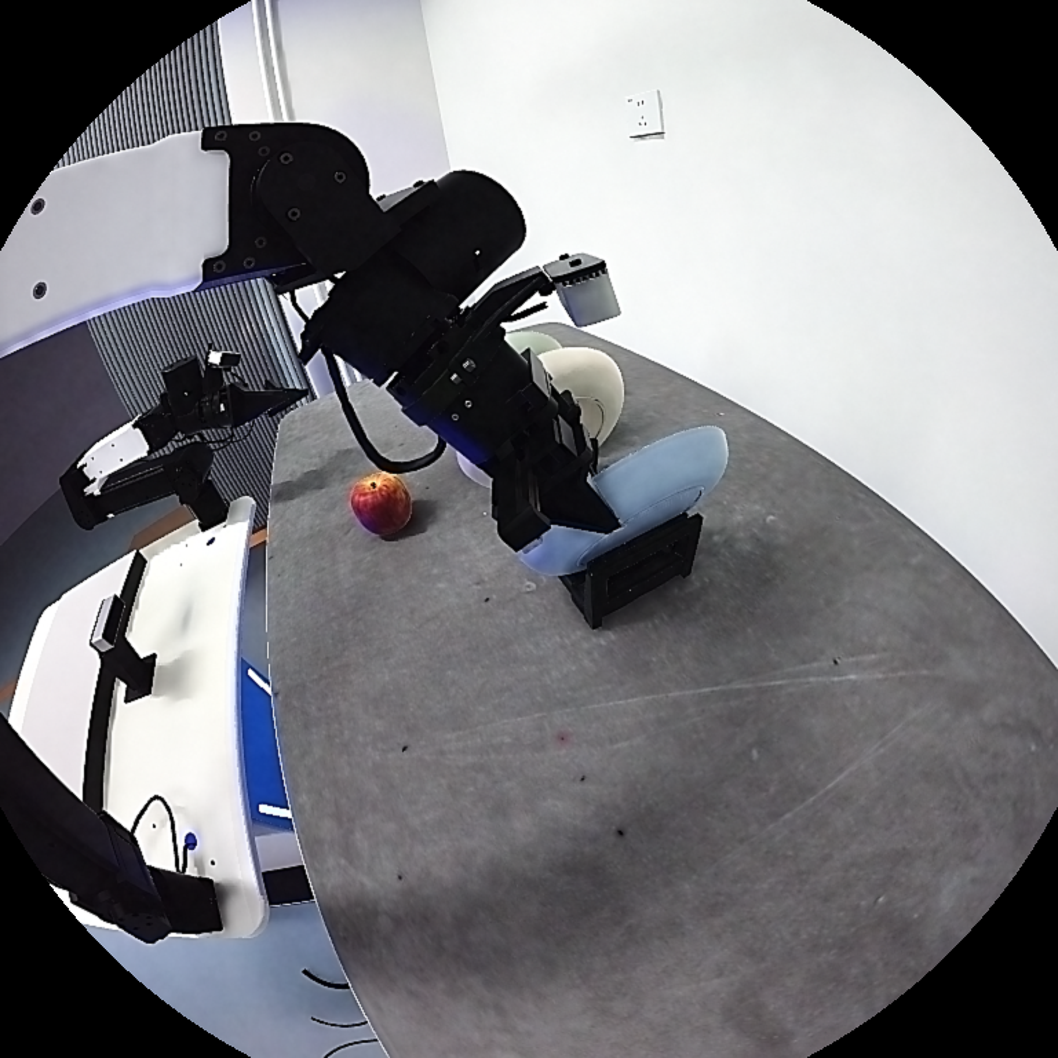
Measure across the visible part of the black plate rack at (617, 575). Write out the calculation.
True size ≈ 12.7 cm
Edge pixels: (574, 604), (698, 540)
Size in the image = sqrt((698 - 574)^2 + (604 - 540)^2) = 140 px
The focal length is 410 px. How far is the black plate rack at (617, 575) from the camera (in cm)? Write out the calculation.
Depth = focal length * true size / size in the image = 410 * 12.7 / 140 = 37.2 cm
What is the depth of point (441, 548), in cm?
45.9
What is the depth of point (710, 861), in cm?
20.3
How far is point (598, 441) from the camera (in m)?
0.457
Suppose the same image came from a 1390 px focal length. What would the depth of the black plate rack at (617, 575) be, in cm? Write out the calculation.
Depth = focal length * true size / size in the image = 1390 * 12.7 / 140 = 126.1 cm
